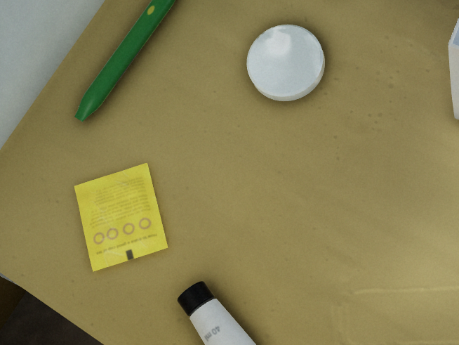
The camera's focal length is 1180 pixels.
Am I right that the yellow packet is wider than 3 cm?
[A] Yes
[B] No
A
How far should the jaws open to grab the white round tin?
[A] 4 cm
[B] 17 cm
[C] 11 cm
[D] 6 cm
D
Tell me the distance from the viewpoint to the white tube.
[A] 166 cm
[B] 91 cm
B
